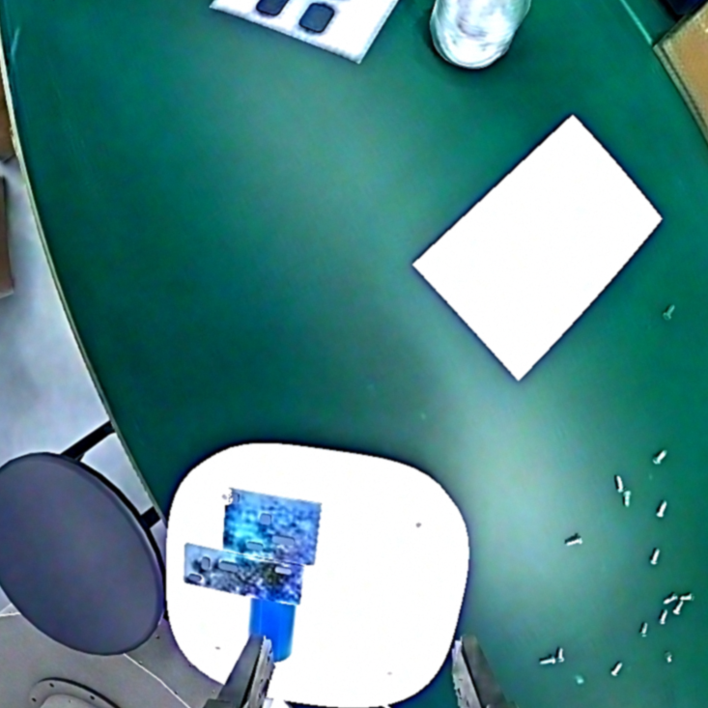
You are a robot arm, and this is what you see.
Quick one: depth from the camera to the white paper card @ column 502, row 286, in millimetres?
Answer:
183 mm.
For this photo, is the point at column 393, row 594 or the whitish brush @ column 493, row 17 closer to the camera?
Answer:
The whitish brush @ column 493, row 17.
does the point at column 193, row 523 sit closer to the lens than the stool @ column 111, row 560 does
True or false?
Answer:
True.
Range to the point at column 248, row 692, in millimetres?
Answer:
117 mm.
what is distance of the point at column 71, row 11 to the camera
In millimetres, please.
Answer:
182 mm.
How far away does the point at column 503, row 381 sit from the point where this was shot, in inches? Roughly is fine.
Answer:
7 in.
